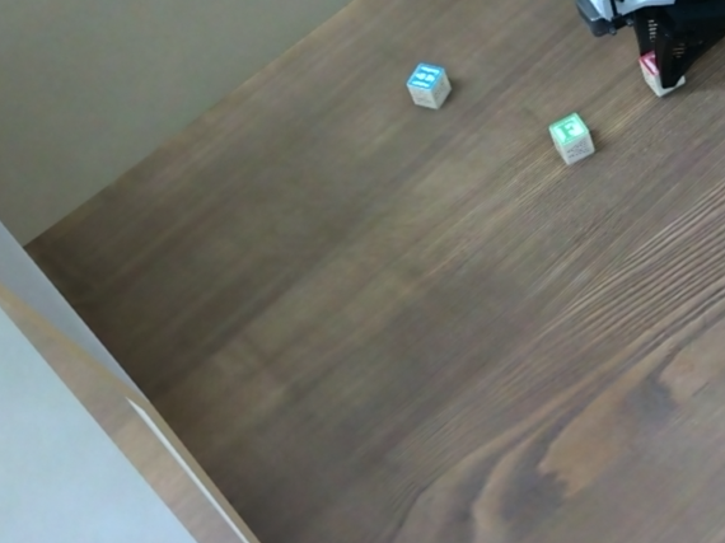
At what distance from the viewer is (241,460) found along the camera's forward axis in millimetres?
1511

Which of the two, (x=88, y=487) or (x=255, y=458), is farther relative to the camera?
(x=88, y=487)

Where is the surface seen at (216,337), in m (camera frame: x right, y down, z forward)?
(-0.141, 0.064, 1.607)

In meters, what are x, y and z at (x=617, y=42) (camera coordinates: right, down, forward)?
(0.259, -0.232, 1.672)

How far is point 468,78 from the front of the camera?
5.603 feet

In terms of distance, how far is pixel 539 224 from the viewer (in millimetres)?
1565

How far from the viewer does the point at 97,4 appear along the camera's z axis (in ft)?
5.408

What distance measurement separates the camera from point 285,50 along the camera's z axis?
71.64 inches

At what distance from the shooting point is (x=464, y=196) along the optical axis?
161.5cm

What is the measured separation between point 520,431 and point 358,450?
0.149 metres

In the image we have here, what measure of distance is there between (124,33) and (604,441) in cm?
65.6

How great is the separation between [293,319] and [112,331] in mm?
194

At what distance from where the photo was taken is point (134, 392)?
81.1cm

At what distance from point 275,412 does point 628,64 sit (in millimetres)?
499

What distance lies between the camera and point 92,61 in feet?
5.520

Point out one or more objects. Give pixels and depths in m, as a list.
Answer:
- blue topped cube [435,85]: 1.678 m
- green topped cube [576,139]: 1.575 m

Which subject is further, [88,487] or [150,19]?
[88,487]

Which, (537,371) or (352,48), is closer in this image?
(537,371)
